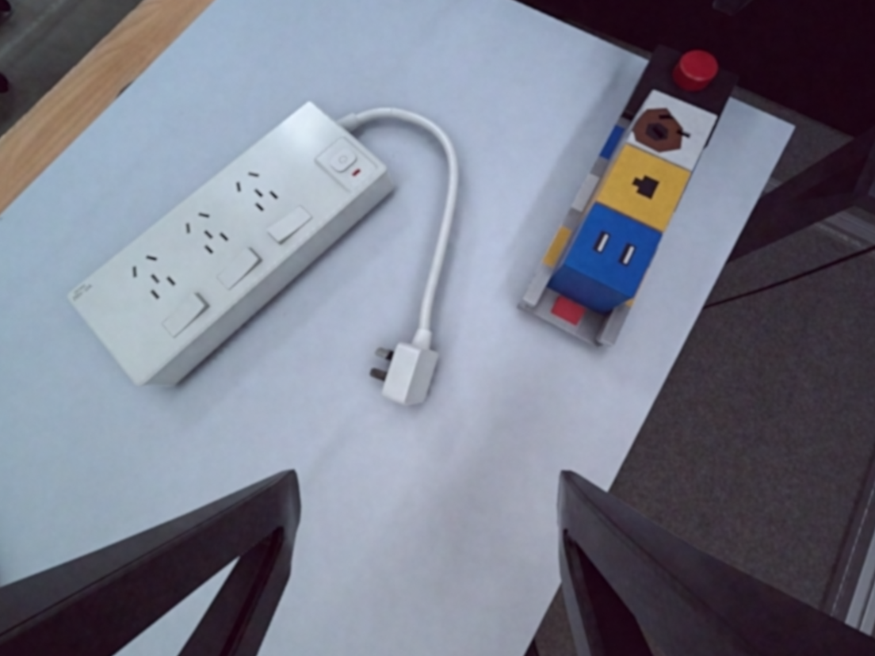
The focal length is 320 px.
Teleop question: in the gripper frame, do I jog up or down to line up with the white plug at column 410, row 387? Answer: down
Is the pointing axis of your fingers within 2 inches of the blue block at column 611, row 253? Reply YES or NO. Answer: NO.
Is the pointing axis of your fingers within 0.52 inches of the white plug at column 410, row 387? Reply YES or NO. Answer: NO.
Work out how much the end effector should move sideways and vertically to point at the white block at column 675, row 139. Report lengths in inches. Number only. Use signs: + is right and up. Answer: (5.7, 5.0)
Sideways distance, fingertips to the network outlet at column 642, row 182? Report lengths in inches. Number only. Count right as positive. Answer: 4.7
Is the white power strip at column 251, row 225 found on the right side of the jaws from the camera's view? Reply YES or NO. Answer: NO.
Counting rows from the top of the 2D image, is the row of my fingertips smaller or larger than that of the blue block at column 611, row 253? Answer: Larger.
